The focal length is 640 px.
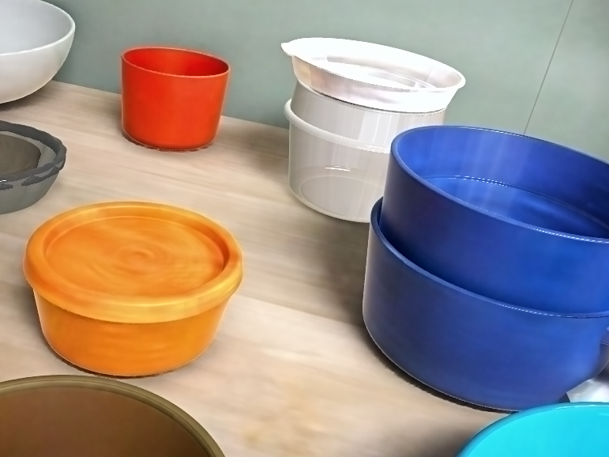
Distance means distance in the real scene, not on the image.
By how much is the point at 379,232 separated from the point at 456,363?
0.056m

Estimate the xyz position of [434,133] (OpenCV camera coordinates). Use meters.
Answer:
(0.058, -0.042, 0.291)

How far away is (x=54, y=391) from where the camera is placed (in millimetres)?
139

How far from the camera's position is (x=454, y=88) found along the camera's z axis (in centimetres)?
33.9

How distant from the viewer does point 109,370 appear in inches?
8.75

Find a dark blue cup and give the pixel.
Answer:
(437, 339)

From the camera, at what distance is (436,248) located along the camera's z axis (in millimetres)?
229

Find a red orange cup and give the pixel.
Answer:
(170, 111)

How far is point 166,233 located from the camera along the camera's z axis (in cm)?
26.0

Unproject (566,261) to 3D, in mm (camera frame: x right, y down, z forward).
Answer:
(84, 11, 211)

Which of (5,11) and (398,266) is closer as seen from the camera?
(398,266)

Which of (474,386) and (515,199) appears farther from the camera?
(515,199)

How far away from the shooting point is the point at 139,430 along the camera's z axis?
5.61 inches

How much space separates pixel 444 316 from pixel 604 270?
0.054 meters

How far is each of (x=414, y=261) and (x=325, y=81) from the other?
0.438 ft

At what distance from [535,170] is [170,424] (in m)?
0.223

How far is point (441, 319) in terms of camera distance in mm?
231

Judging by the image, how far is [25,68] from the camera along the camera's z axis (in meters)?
0.405

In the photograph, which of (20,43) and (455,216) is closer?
(455,216)
